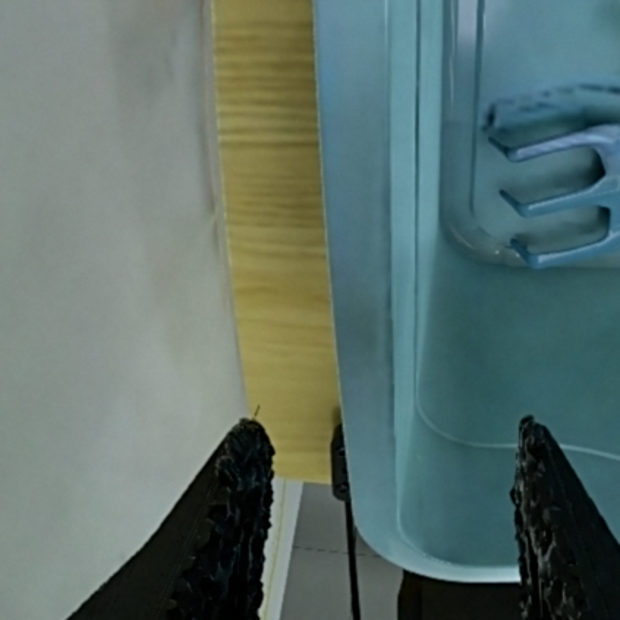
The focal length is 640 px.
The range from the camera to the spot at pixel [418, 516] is twenty centimetres.
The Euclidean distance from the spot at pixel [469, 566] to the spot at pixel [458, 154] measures nineteen centimetres.
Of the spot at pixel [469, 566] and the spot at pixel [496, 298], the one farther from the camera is the spot at pixel [496, 298].
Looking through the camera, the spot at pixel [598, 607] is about seven centimetres away.
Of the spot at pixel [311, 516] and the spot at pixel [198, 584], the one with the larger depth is the spot at pixel [311, 516].
